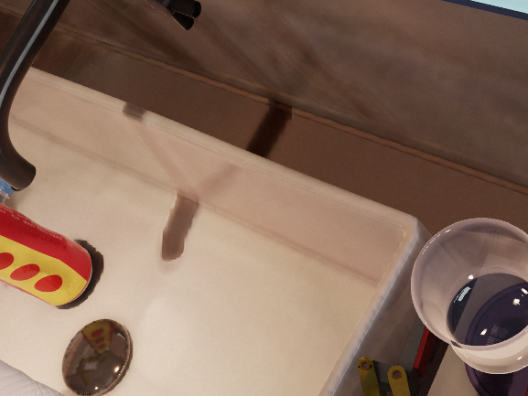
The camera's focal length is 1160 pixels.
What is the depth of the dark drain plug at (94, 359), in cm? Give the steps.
Real size ≈ 6.8 cm
Edge pixels: (77, 394), (114, 321)
Size in pixels = sqrt((114 - 77)^2 + (394 - 321)^2) = 82 px
Distance from the camera = focal length * real size / size in pixels = 1160 * 6.8 / 82 = 96.2 cm
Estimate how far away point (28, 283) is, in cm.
98.9
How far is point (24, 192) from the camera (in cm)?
111.9
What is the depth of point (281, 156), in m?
1.041
